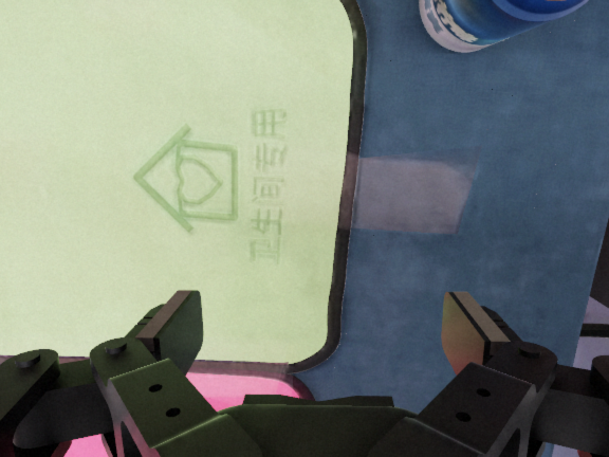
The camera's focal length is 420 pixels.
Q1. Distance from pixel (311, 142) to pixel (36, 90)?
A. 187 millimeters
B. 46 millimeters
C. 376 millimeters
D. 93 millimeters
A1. A

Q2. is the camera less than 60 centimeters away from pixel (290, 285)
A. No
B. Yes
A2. B

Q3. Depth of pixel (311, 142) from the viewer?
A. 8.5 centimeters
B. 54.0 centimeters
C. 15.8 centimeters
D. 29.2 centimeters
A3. D

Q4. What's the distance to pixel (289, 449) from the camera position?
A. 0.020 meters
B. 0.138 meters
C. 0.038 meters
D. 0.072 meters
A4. D

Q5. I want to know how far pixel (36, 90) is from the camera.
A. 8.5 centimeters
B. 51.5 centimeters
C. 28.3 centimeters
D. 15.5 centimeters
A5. C

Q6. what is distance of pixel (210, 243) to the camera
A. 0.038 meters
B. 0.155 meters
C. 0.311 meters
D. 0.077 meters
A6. C

